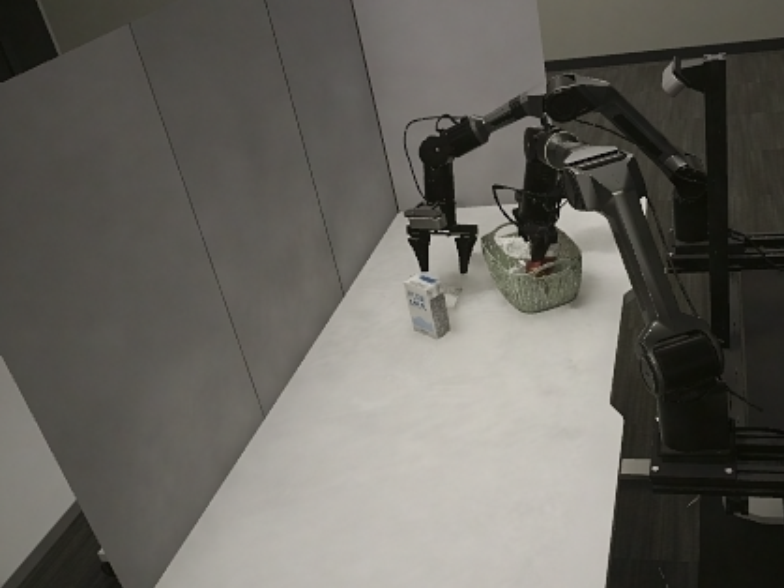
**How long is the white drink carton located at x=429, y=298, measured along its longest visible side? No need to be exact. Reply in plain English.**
Around 12 cm, longest side.

